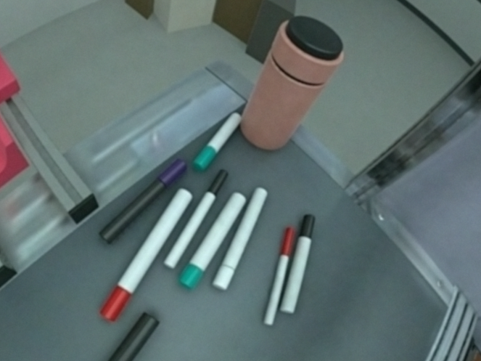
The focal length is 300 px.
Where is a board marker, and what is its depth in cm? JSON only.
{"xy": [305, 228], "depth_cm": 29.8}
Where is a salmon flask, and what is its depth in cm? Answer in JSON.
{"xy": [284, 67], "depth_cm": 24.7}
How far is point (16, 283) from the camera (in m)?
0.235
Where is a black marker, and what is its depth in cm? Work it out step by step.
Location: (146, 195)
Opposite edges: (103, 239), (184, 161)
Size in the image = √((184 - 103)² + (239 - 161)²) = 112 px
Real size ≈ 11.3 cm
Distance from the camera = focal length · real size / size in the image = 300 · 11.3 / 112 = 30.3 cm
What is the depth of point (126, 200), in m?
0.295
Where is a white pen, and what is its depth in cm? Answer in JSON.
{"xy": [220, 178], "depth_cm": 31.1}
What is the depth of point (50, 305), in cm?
23.4
